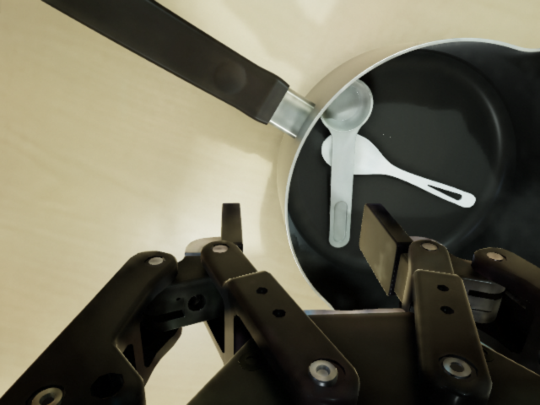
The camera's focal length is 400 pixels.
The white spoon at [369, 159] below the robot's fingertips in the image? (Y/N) N.
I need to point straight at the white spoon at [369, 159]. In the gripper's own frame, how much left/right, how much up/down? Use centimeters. 8.4 cm to the right, 2.1 cm down.
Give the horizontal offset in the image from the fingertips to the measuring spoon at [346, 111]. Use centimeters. 6.3 cm to the right.
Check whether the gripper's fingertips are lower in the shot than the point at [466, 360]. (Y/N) N.
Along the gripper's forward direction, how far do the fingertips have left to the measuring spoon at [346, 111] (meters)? 0.161 m.
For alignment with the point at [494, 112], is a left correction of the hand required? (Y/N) N.
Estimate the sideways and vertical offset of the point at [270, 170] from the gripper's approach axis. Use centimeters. 0.2 cm to the right, 3.2 cm down.
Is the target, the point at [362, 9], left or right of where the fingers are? Right.
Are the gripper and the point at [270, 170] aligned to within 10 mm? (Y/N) N.
